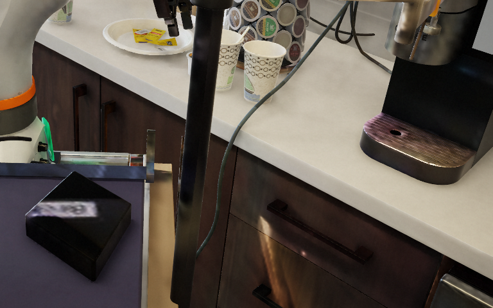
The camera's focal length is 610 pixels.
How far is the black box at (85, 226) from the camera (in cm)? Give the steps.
Physical size ≈ 10.0 cm
Endpoints: (41, 199), (116, 245)
Size in the image = √((116 − 41)² + (245 − 199)²) = 88 px
Distance from the camera = focal length × physical size / size in the image = 610 × 10.0 / 88 = 69.3 cm
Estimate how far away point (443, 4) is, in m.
0.964
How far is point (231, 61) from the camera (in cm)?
126.8
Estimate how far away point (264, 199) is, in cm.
120.9
